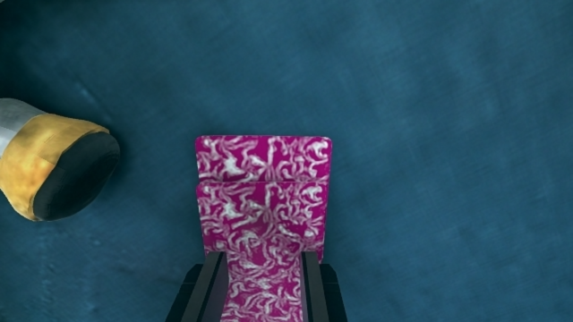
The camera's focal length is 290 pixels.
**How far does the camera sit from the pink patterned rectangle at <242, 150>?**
It's about 12.5cm away.

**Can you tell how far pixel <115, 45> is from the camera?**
That's 10.9cm.

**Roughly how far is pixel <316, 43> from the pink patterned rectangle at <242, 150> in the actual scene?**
They're about 5.2cm apart.

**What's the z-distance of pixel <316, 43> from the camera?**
Somewhere near 11.0cm.

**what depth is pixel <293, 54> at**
11.1cm, roughly.

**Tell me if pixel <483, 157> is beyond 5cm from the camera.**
yes

